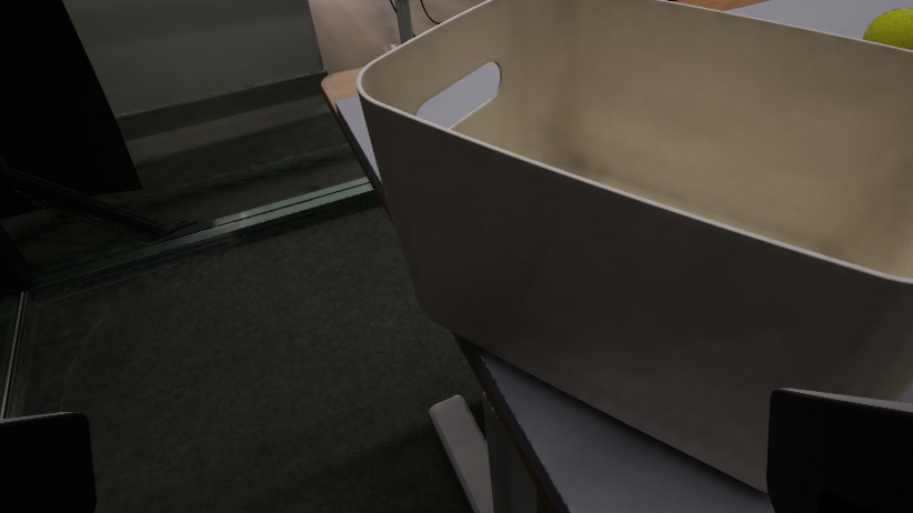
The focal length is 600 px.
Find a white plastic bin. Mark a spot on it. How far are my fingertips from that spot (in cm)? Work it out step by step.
Where the fingertips would meet: pixel (431, 448), depth ~ 8.0 cm
White plastic bin: pixel (633, 287), depth ~ 22.6 cm
Ahead = object depth - fingertip depth = 22.6 - 8.0 = 14.6 cm
Right of the fingertips ~ 4.9 cm
Down from the fingertips ~ 0.1 cm
Distance = sqrt(ahead**2 + right**2 + down**2) = sqrt(14.6**2 + 4.9**2 + 0.1**2) = 15.4 cm
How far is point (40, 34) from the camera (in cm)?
103.7
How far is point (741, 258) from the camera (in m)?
0.192
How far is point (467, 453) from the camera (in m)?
0.914
